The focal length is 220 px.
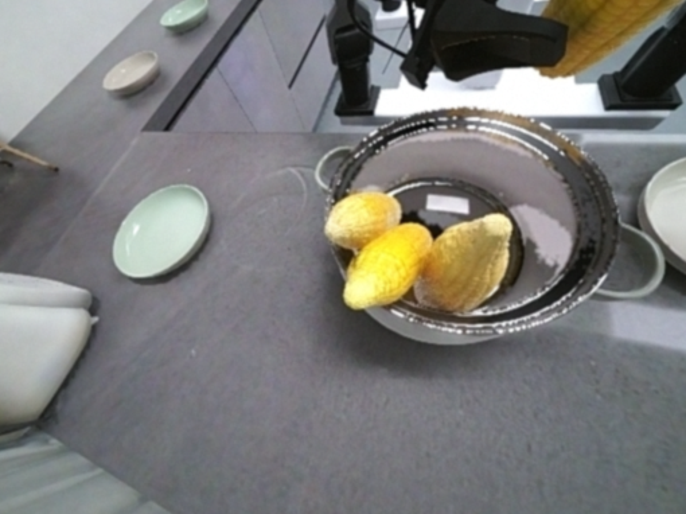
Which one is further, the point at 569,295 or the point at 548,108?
the point at 548,108

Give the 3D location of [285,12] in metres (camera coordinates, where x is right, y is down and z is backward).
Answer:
(-0.289, -1.230, -1.112)

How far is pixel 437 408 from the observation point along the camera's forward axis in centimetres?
25.6

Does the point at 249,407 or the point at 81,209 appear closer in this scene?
the point at 249,407

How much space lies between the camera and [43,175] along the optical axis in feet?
2.069

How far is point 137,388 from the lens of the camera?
335mm

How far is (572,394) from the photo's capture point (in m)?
0.239

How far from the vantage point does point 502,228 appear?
0.294 feet

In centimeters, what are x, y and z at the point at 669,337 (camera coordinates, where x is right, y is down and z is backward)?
(35.8, 8.8, -24.2)

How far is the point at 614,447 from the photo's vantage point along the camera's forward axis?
21.8 centimetres

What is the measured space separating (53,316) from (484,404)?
0.611 metres

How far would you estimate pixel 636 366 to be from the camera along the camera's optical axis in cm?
23.7

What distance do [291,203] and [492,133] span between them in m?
0.317

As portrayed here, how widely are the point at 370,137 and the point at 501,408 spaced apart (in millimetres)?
339

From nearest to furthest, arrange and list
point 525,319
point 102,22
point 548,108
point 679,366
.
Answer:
1. point 525,319
2. point 679,366
3. point 548,108
4. point 102,22

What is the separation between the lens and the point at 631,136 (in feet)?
1.109

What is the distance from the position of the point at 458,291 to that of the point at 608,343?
26.9 centimetres
